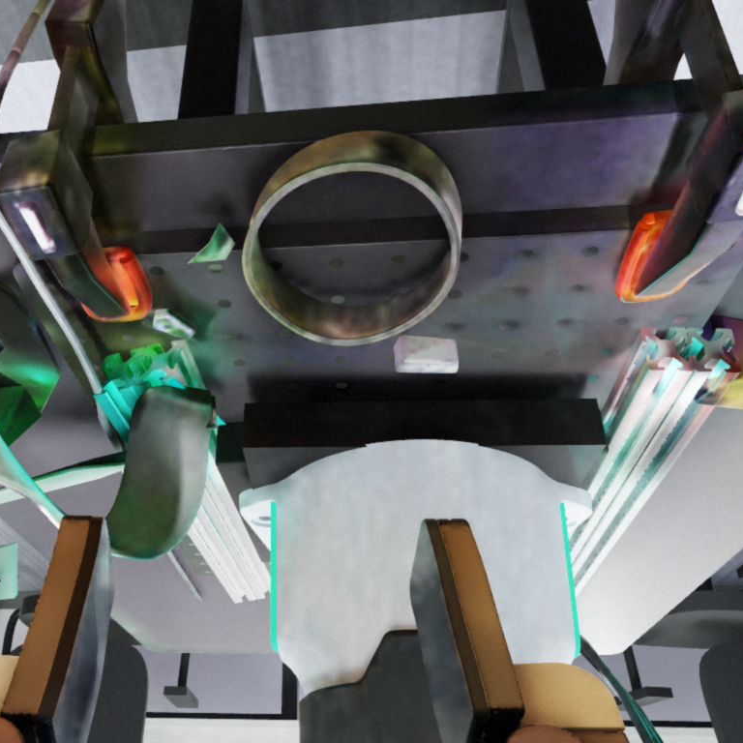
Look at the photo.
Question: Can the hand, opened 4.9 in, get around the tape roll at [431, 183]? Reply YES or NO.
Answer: YES

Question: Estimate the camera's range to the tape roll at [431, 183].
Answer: 275 mm

